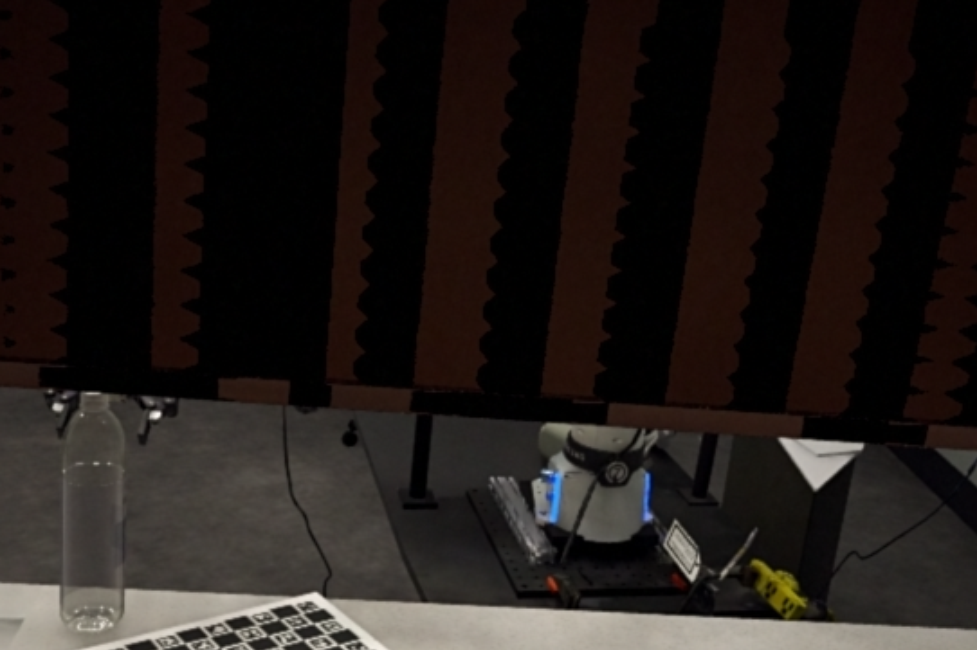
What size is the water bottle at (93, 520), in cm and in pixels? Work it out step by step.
True size ≈ 26.7 cm
Endpoints: (93, 408), (93, 631)
Size in pixels = 631 - 408 = 223 px
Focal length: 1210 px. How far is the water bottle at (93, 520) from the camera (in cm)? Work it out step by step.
Depth = focal length · true size / size in pixels = 1210 · 26.7 / 223 = 144.9 cm
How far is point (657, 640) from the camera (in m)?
1.532
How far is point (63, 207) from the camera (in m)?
0.757
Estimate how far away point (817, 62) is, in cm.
76.4
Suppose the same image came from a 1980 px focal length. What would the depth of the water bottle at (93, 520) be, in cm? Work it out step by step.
Depth = focal length · true size / size in pixels = 1980 · 26.7 / 223 = 237.1 cm
